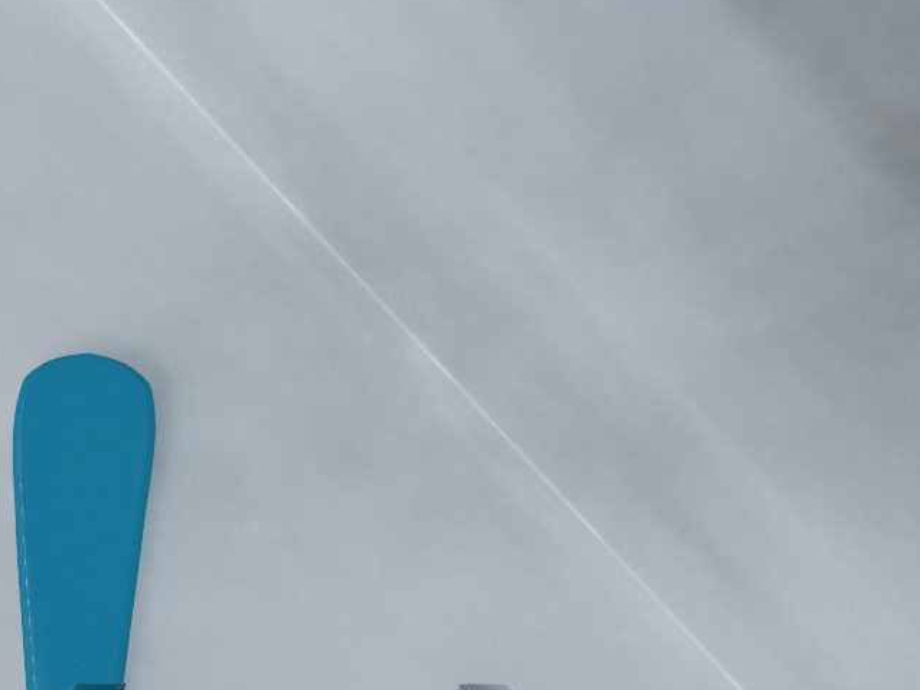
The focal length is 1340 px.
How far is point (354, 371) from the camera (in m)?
0.232
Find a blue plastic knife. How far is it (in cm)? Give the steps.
Pixel: (74, 601)
Opposite edges: (17, 549), (141, 549)
Span in pixels = 141 − 17 = 124 px
True span ≈ 2.0 cm
Distance = focal length × true span ÷ span in pixels = 1340 × 2.0 ÷ 124 = 21.6 cm
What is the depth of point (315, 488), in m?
0.232
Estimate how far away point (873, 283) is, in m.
0.151
